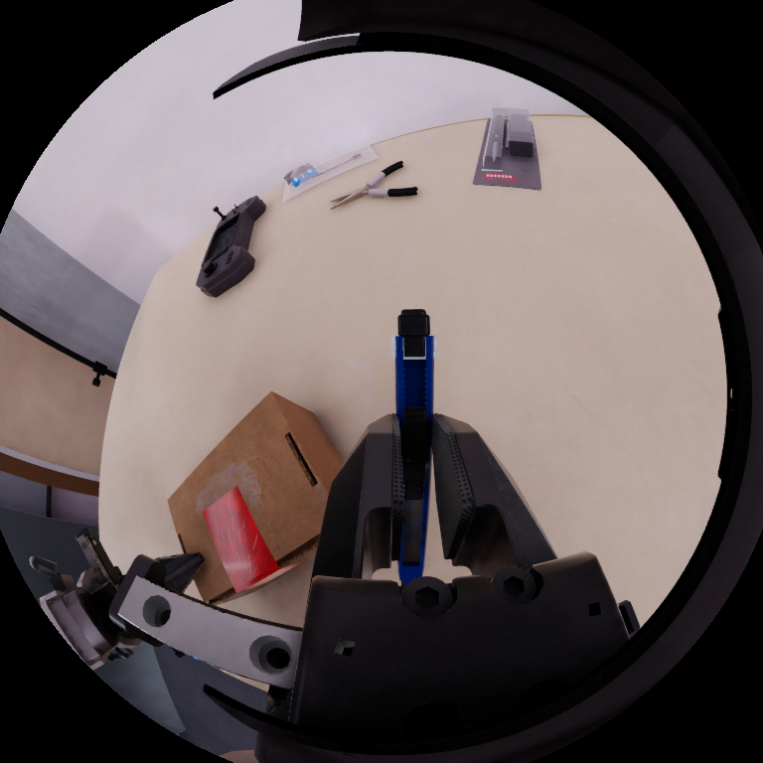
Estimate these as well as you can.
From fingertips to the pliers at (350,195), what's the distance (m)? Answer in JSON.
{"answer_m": 0.353}
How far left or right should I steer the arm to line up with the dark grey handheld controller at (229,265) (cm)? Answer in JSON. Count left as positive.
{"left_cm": 22.3}
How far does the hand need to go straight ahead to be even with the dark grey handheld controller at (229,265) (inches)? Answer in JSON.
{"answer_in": 10.3}
